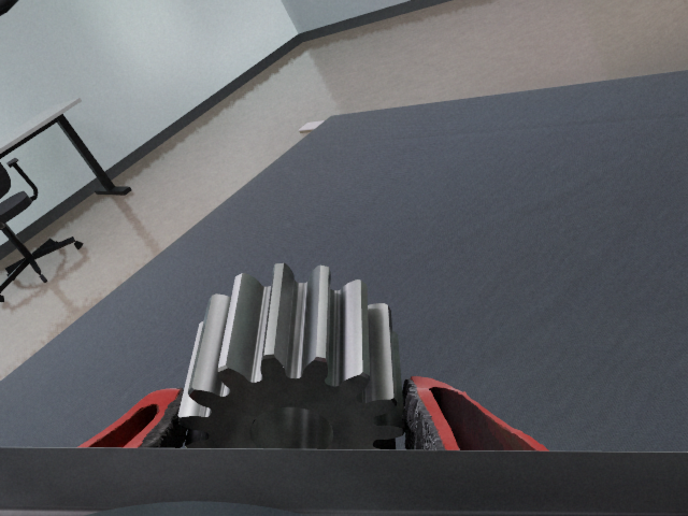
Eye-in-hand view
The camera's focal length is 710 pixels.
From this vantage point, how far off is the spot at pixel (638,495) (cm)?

Roughly 5.5 centimetres.

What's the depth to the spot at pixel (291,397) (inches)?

It's roughly 5.0 inches from the lens.

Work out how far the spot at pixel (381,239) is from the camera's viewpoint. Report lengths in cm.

I'd say 68.6 centimetres.

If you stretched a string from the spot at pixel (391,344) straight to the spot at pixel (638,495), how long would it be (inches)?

approx 3.3 inches

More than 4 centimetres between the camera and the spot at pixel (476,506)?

Yes.

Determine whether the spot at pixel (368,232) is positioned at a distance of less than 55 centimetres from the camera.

No.

